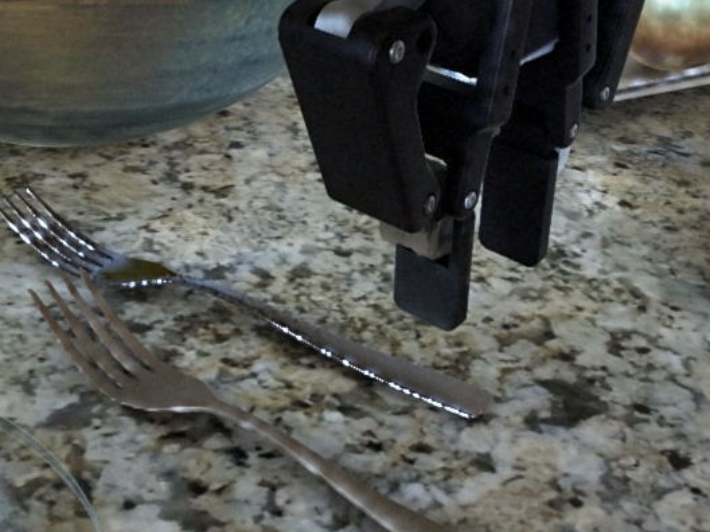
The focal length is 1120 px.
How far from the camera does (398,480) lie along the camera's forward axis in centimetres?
35.1

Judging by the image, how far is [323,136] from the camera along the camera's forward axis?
0.847 feet

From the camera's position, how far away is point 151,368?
0.389m

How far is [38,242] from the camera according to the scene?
17.46 inches

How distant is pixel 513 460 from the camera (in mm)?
365

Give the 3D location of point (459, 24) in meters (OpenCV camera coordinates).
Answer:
(0.024, -0.056, 0.254)

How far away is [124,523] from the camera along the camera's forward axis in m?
0.325

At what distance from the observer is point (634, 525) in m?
0.342

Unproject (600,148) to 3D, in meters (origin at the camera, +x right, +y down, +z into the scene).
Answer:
(0.137, -0.065, 0.612)

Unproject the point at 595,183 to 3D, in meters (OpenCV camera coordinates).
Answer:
(0.124, -0.043, 0.569)

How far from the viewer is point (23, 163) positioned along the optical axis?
52.3 centimetres

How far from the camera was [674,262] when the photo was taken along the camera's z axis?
1.636ft
